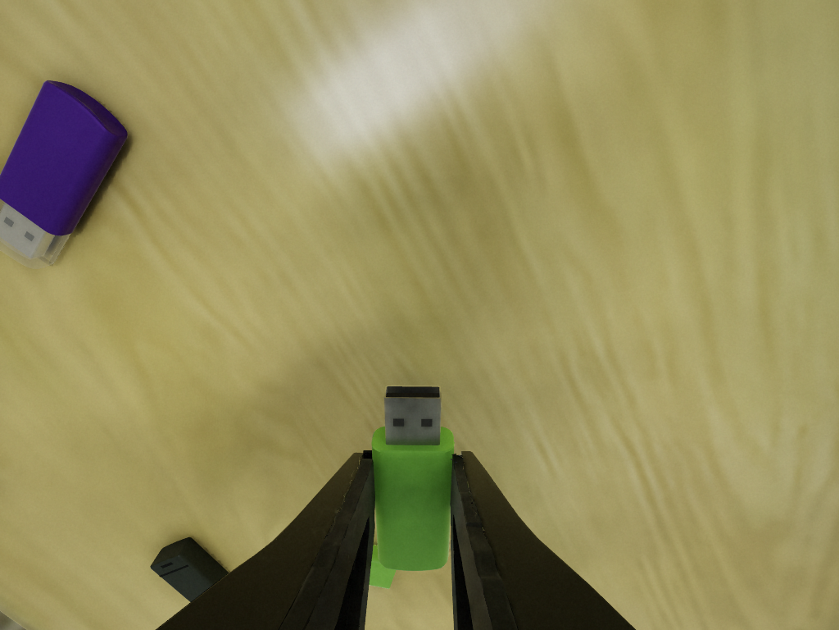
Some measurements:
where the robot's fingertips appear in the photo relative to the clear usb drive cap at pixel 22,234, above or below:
Below.
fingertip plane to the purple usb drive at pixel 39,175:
40 mm.
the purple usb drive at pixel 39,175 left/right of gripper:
Left.
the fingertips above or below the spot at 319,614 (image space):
Above.
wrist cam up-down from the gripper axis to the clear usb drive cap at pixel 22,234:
Up 48 mm.
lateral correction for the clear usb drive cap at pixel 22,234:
Left.
